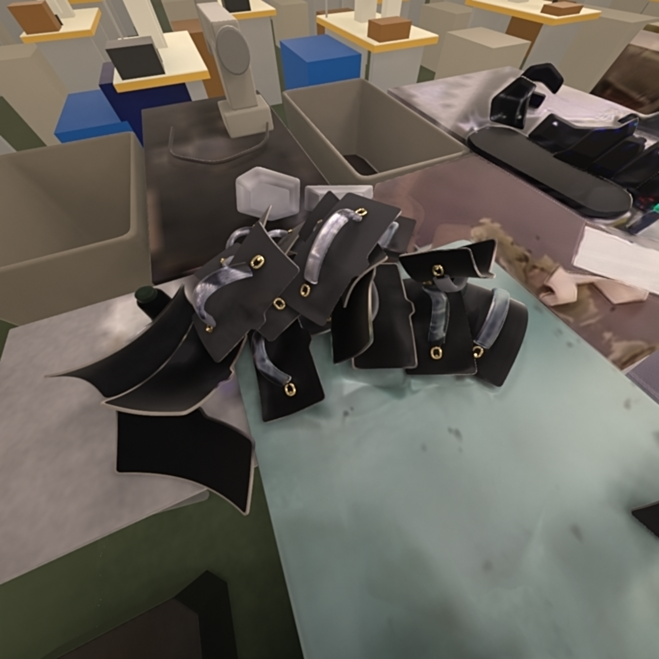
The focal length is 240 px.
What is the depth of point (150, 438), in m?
0.39
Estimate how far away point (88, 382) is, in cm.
44.4
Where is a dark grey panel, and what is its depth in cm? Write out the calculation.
Location: (238, 298)
Endpoints: (215, 271), (265, 317)
Apparent span = √((265 − 215)² + (317 − 271)²) = 68 px
Actual span ≈ 10.9 cm
Distance from the camera = focal length × actual span / apparent span = 240 × 10.9 / 68 = 38.5 cm
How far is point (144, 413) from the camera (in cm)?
32.4
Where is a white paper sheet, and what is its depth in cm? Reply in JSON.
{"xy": [606, 248], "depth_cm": 64.9}
